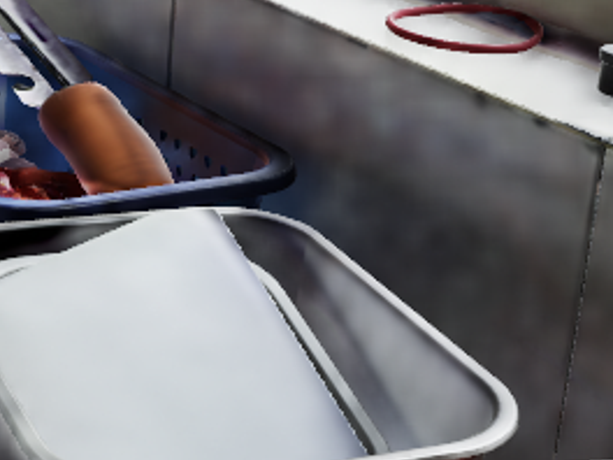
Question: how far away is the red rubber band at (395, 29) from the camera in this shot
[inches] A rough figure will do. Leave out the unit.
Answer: 17

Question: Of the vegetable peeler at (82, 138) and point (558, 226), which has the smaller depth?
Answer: point (558, 226)

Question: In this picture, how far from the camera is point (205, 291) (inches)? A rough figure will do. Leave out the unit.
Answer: 15

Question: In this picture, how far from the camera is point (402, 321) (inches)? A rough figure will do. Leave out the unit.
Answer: 14

